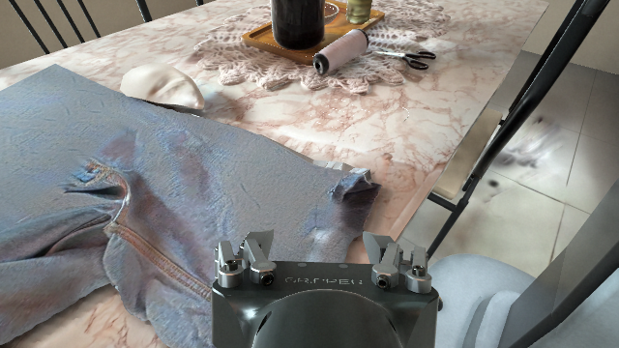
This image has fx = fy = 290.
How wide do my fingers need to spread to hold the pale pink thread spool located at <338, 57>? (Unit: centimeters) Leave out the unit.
4.5

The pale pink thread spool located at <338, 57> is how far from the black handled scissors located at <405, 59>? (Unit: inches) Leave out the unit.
5.9

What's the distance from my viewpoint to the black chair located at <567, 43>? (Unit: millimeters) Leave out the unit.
444

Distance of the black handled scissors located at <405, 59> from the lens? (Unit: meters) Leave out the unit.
0.584

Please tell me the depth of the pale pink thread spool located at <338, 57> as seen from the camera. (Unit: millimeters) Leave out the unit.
539

